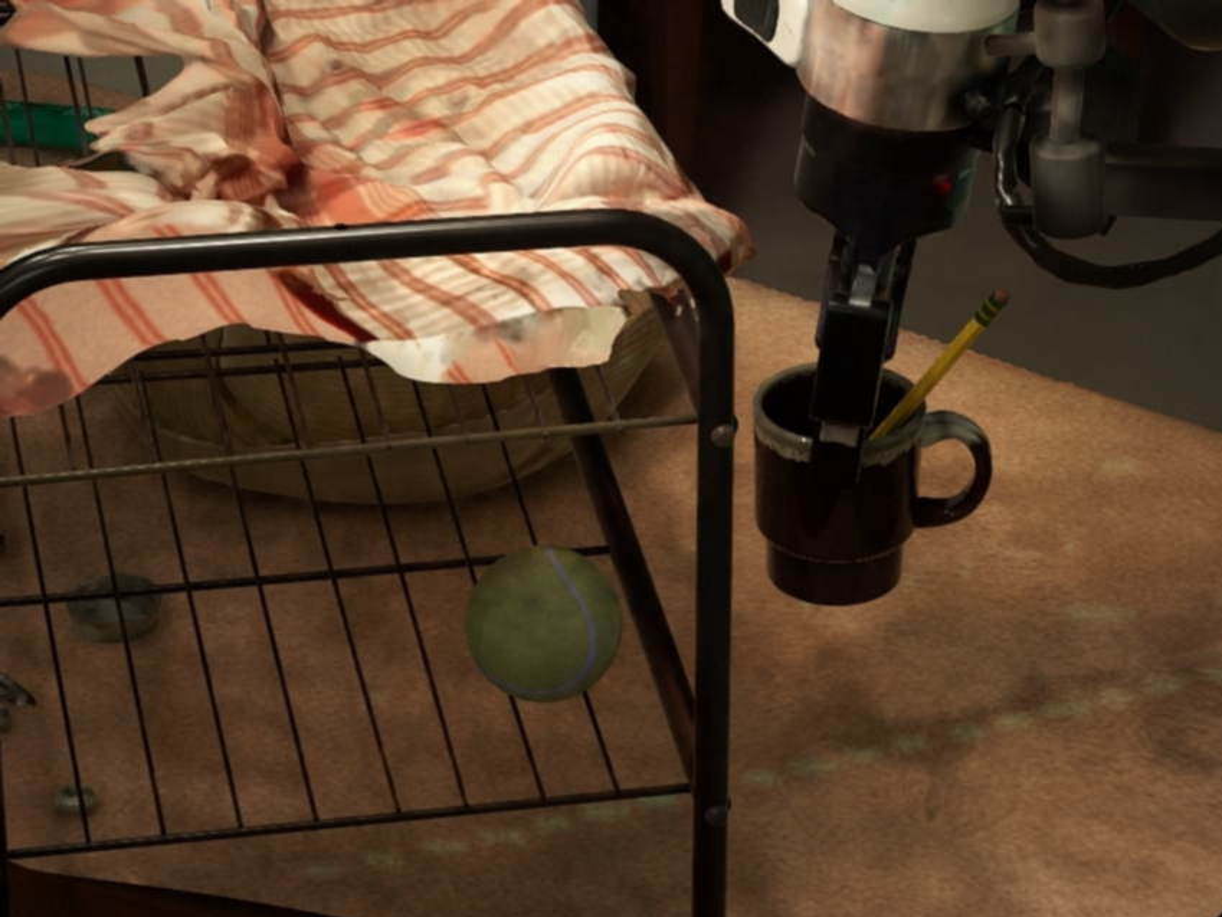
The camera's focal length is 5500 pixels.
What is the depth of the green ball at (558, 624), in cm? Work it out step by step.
Actual span: about 6.4 cm
Opposite edges: (465, 624), (623, 624)
Span in pixels = 623 - 465 = 158 px
Distance from the camera = focal length * actual span / span in pixels = 5500 * 6.4 / 158 = 222.8 cm
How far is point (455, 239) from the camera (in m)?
2.041
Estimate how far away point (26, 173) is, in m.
2.188
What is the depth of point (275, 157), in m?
2.243
